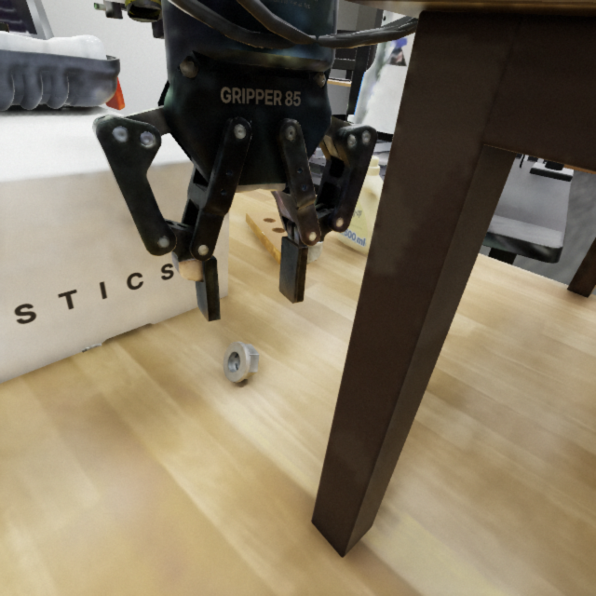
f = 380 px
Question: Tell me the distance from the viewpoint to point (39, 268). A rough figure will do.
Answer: 20 cm.

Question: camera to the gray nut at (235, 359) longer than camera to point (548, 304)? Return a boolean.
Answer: False

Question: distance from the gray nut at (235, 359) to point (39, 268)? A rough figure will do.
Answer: 12 cm.

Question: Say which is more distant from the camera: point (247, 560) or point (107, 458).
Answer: Point (107, 458).

